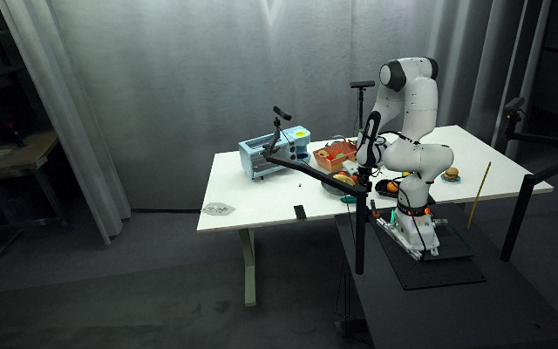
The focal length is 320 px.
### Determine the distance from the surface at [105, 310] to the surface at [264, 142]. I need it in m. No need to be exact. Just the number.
1.6

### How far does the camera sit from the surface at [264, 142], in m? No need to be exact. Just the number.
2.1

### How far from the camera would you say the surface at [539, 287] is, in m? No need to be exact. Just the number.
2.0

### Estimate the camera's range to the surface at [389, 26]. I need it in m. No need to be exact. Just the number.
2.5

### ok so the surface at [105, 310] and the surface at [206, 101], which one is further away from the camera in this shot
surface at [206, 101]

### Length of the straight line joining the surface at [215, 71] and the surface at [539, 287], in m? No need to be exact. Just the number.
2.7

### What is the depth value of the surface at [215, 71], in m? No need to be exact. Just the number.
2.5

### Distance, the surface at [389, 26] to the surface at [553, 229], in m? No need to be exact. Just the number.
2.0

